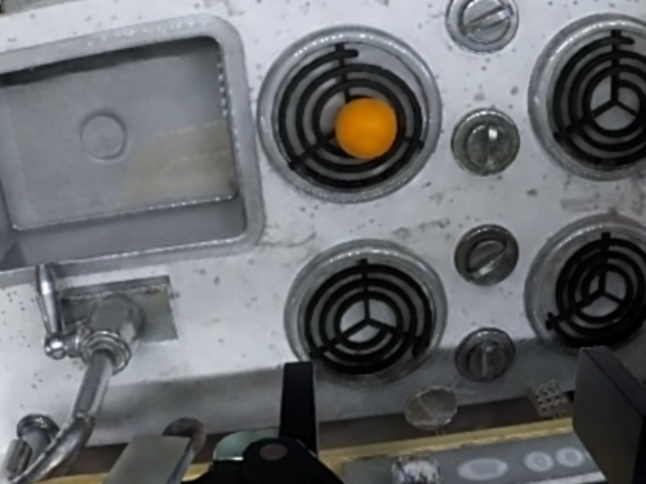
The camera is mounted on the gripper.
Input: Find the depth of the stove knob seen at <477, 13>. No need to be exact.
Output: 50 centimetres
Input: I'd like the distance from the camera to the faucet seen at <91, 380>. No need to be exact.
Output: 48 centimetres
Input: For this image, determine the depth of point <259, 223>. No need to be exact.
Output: 56 centimetres
